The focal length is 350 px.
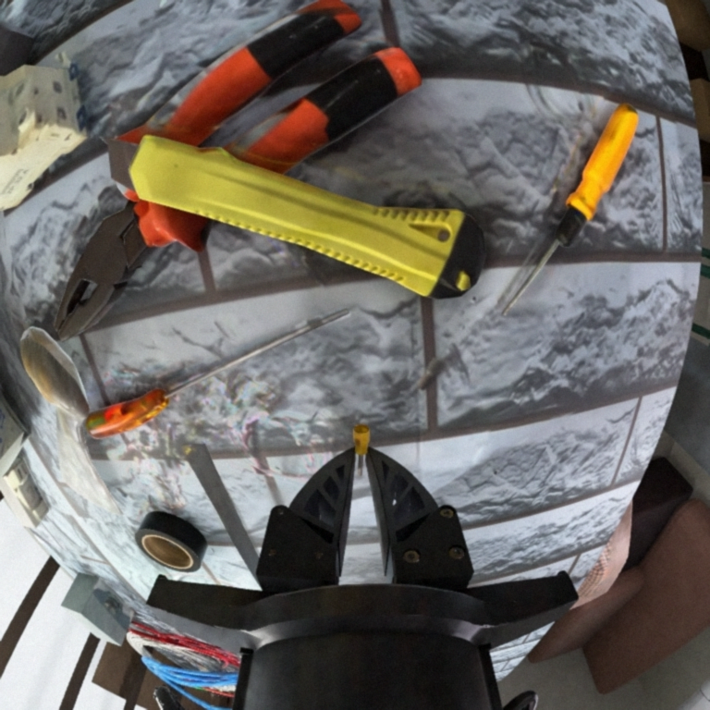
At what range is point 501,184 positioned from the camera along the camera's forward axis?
0.438ft

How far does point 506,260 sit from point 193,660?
0.648m

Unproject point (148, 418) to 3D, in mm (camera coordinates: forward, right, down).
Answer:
(167, -114, 35)

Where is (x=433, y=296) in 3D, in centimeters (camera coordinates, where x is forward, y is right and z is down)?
(14.5, 3.3, -2.5)

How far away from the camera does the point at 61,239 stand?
0.138 meters

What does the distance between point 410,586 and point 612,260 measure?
17.9 cm

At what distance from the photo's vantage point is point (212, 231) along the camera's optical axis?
0.467 ft

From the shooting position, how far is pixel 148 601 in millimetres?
83

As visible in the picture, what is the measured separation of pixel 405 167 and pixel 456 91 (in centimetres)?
4.5

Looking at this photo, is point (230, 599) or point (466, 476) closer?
point (230, 599)

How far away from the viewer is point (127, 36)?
0.096 m

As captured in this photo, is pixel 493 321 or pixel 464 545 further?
pixel 493 321

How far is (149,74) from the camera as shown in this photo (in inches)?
4.25

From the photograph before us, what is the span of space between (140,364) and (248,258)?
0.089 meters

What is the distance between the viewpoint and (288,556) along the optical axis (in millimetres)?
98

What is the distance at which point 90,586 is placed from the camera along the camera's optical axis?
0.267 metres

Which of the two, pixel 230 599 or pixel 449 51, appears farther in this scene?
pixel 449 51
